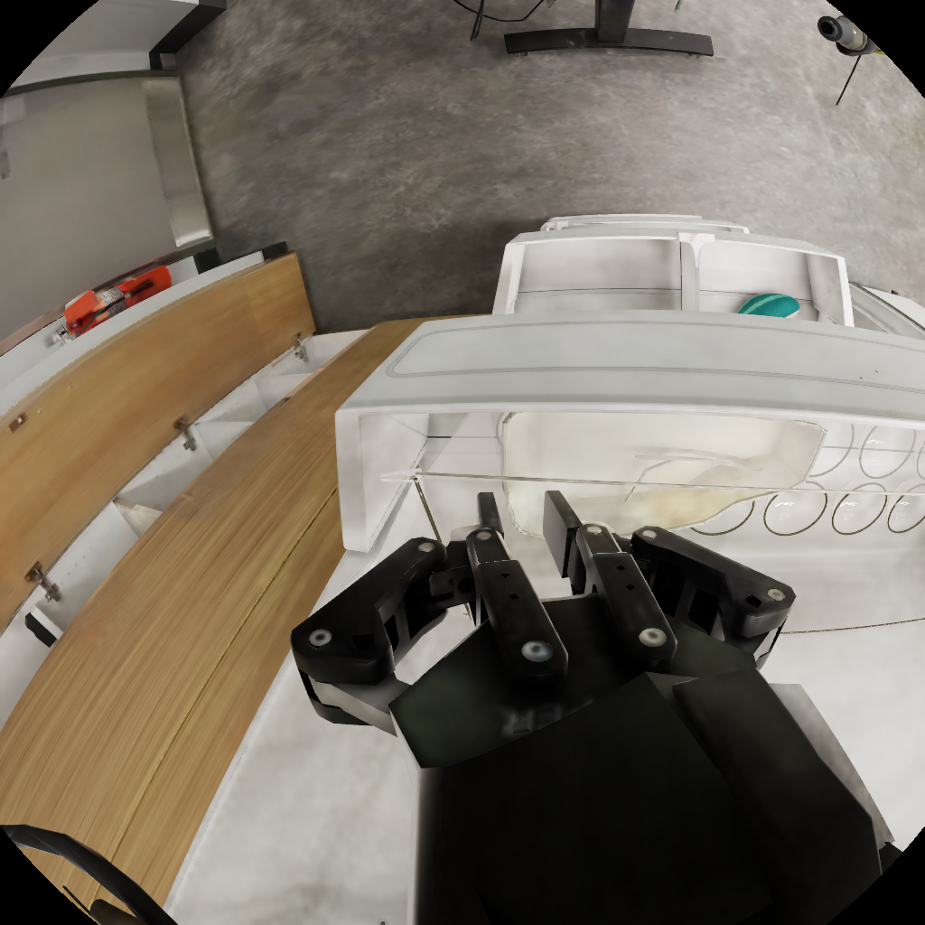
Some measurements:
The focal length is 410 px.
From the jaws, how far left or right is the spot at pixel (547, 259)?
Right by 0.094 m
From the jaws, how far left or right is the spot at pixel (602, 229)?
Right by 0.147 m
From the jaws, how far left or right is the spot at pixel (228, 752)?
Left by 0.281 m
